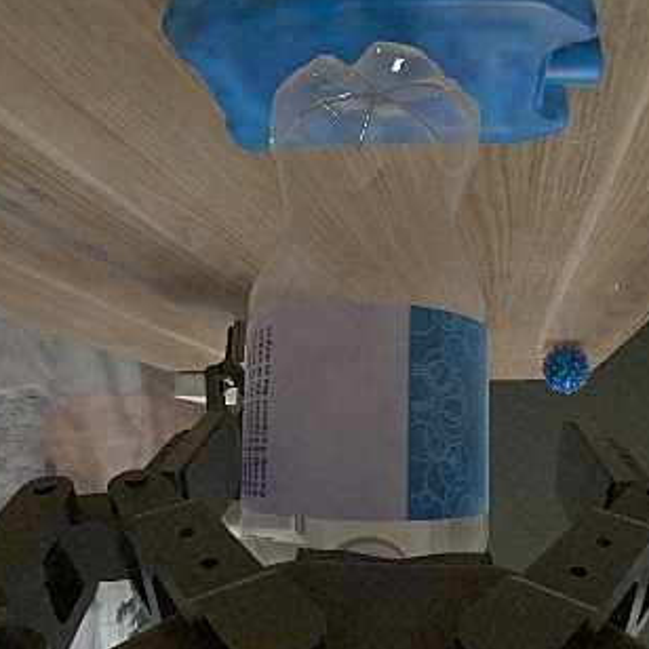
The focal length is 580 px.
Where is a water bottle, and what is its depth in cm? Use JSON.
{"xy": [329, 361], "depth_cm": 13.2}
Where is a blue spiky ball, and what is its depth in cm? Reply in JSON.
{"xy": [569, 371], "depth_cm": 70.7}
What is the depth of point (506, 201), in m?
0.33
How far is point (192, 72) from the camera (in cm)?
20.2
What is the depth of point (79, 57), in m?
0.18
